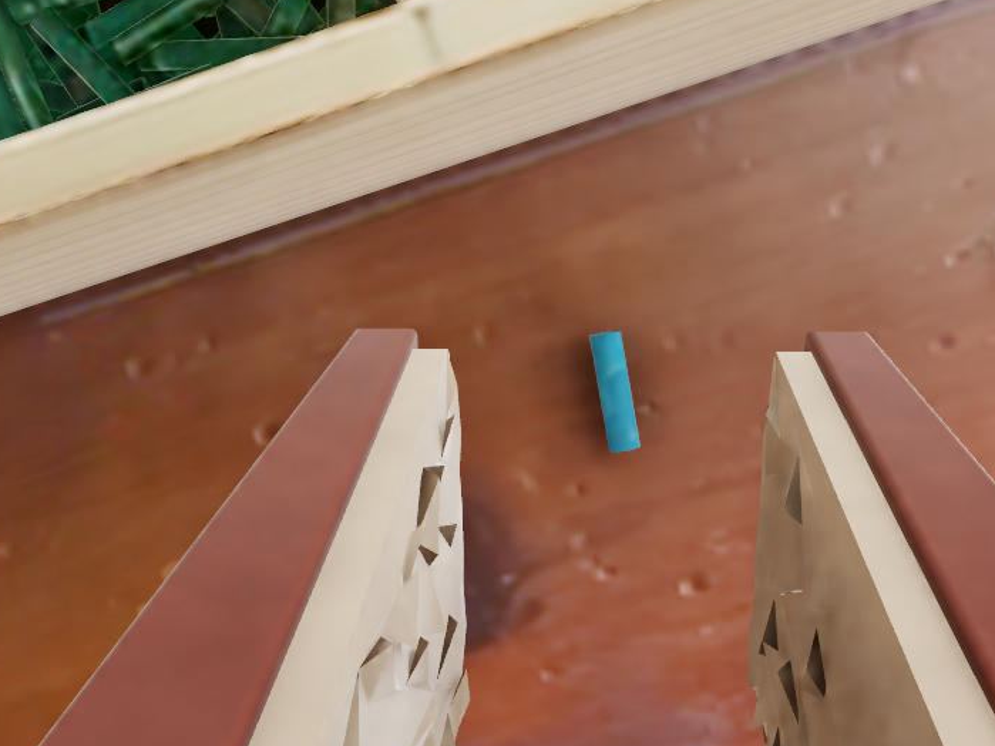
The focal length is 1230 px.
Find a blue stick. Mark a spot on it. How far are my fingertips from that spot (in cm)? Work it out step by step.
Where the fingertips would meet: at (608, 519), depth ≈ 7.4 cm
Blue stick: at (609, 360), depth ≈ 14.6 cm
Ahead = object depth − fingertip depth = 14.6 − 7.4 = 7.2 cm
Right of the fingertips ≈ 0.2 cm
Down from the fingertips ≈ -1.3 cm
Distance = √(ahead² + right² + down²) = √(7.2² + 0.2² + (-1.3)²) = 7.3 cm
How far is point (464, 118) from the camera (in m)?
0.112
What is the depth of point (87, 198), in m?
0.089
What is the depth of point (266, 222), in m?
0.143
